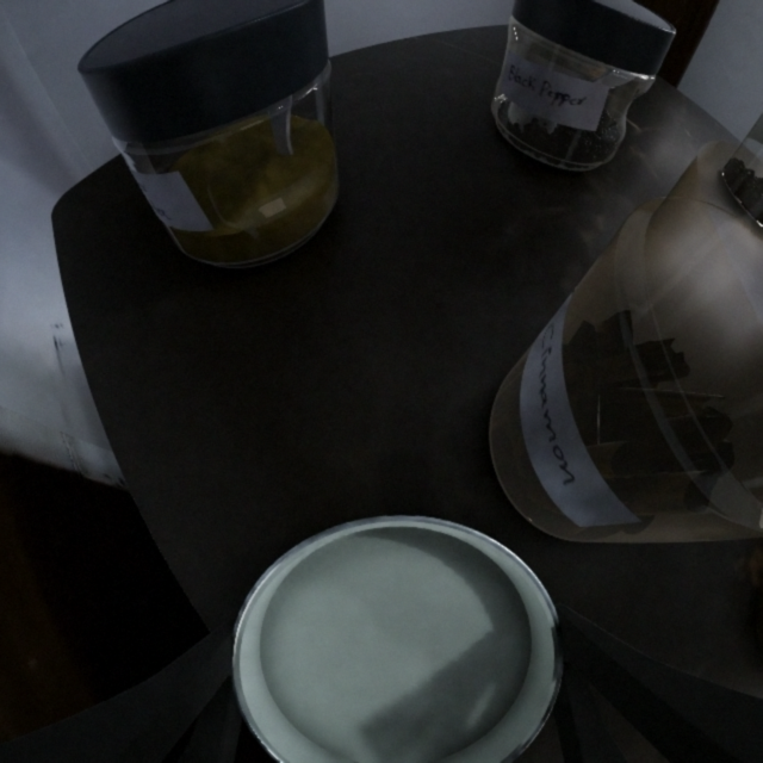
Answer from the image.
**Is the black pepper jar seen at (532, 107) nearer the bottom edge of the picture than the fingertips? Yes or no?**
No.

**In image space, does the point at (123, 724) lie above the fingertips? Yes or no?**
No.

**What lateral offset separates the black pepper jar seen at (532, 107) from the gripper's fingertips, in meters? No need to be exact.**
Something like 0.08 meters right.

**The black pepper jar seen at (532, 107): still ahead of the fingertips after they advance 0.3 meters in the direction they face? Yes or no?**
No

